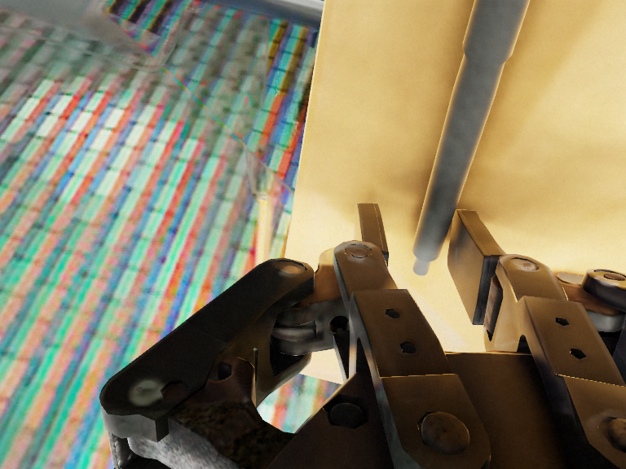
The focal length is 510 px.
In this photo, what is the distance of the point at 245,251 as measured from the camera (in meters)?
0.652

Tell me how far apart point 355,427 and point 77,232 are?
63.3 centimetres

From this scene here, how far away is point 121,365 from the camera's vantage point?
0.556 m

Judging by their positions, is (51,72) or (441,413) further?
(51,72)

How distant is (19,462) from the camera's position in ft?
1.622

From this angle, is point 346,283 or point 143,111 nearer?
point 346,283

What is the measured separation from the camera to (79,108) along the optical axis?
0.754m

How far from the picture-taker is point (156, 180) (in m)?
0.698

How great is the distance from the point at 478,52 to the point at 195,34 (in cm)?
86.0

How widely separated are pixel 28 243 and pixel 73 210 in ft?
0.221

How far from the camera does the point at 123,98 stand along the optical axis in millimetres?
775

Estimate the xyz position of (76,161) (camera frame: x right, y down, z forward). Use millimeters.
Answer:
(-326, -100, 700)

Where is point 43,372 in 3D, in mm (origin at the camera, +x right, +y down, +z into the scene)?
(-287, 147, 543)

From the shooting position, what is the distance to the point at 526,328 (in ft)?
0.334

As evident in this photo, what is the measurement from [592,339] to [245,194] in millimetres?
629

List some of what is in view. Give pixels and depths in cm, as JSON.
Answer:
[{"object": "pen", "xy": [487, 26], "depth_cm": 10.4}]

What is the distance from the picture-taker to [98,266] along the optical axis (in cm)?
61.7

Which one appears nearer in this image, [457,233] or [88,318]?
[457,233]
